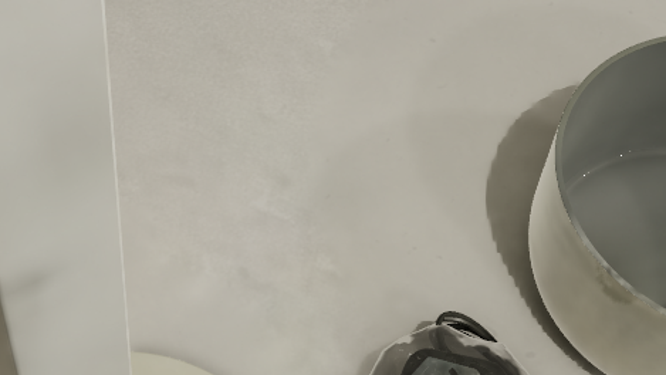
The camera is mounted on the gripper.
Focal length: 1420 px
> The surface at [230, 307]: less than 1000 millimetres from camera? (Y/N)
Y
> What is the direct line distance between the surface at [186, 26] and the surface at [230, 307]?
214 millimetres
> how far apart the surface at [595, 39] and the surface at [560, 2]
37 millimetres
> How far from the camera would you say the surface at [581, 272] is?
775 millimetres
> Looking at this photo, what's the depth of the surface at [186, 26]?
952 millimetres
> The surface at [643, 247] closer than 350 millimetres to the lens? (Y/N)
N
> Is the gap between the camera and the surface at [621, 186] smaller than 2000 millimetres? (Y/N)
Y
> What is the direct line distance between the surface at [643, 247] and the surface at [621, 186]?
44 millimetres
